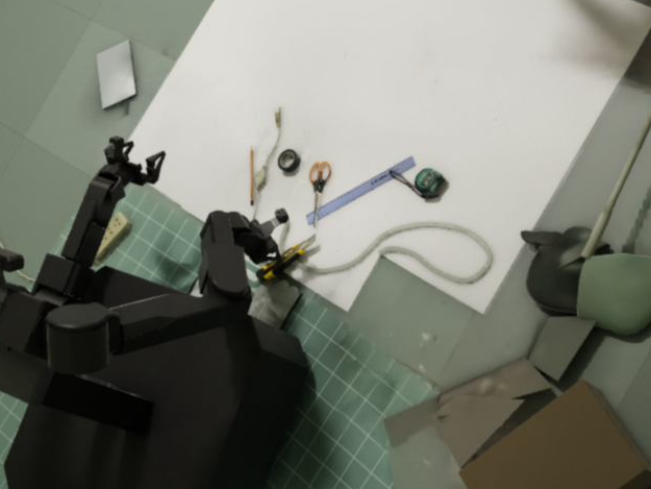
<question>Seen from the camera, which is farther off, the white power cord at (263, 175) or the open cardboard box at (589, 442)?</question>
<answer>the white power cord</answer>
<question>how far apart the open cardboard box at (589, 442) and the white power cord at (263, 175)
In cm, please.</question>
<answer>117 centimetres</answer>
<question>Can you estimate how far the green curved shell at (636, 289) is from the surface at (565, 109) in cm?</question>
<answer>50 centimetres</answer>
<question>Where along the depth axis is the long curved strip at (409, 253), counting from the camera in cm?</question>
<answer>309 centimetres</answer>
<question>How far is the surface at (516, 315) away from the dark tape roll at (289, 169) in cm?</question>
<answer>75 centimetres</answer>
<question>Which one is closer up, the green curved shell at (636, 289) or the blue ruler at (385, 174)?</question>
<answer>the green curved shell</answer>
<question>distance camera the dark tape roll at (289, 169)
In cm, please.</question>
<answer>333 centimetres</answer>
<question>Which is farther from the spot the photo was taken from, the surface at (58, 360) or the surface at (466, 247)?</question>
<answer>the surface at (466, 247)</answer>
